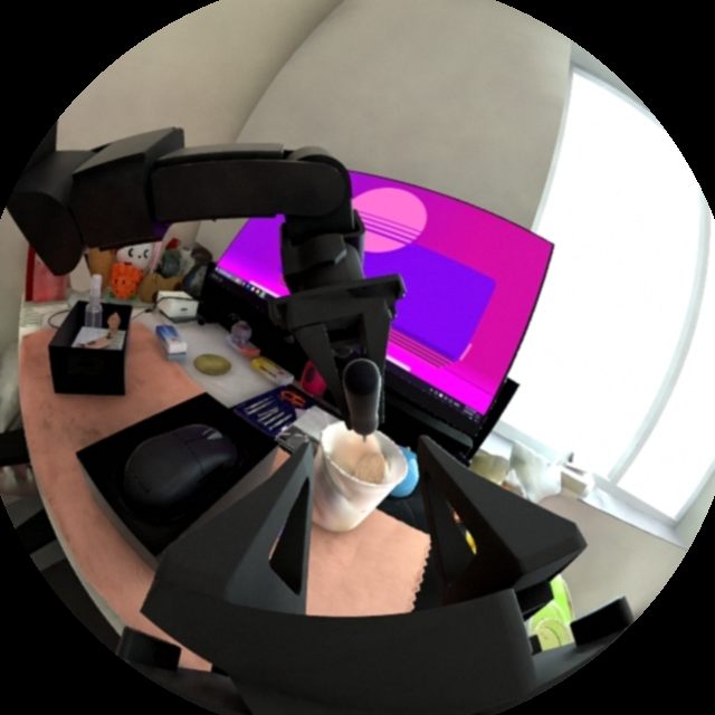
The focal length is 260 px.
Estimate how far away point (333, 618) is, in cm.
2.7
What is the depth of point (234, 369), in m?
0.470
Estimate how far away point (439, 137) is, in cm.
43.2
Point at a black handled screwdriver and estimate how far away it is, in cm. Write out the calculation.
Pixel: (361, 404)
Edges: (347, 401), (378, 401)
Size in pixels = 378 - 347 = 31 px
True size ≈ 1.8 cm
Distance from the camera = focal length * true size / size in pixels = 260 * 1.8 / 31 = 15.1 cm
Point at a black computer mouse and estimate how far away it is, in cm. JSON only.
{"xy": [178, 456], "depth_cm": 16.9}
